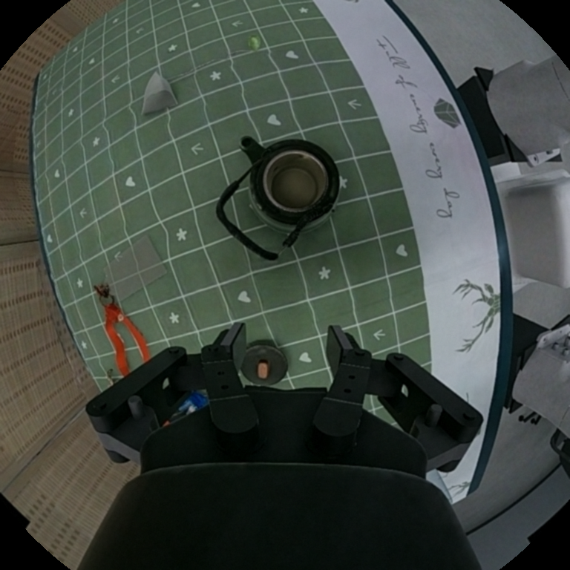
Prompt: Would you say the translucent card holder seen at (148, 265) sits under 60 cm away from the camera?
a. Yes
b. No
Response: a

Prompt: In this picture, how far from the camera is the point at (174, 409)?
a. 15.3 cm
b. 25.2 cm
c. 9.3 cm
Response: c

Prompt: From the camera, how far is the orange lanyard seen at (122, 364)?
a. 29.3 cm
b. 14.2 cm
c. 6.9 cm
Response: a

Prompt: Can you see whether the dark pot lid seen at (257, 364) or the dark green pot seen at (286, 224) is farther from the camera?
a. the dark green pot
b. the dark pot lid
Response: b

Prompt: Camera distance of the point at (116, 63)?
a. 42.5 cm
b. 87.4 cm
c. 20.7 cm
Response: c

